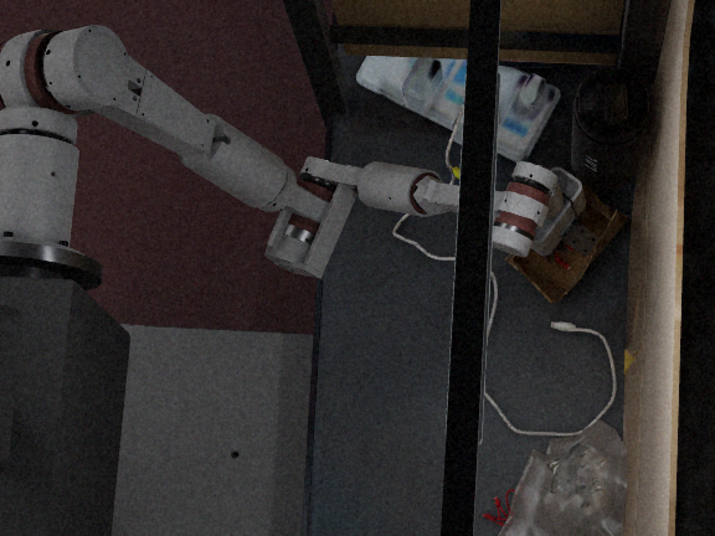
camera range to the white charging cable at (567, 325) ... 241 cm
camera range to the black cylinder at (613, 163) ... 232 cm
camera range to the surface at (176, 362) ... 281 cm
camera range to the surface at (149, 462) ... 278 cm
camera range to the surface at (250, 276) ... 324 cm
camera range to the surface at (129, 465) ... 278 cm
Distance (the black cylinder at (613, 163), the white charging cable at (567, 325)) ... 22 cm
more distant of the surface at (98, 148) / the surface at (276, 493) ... The surface at (98, 148)
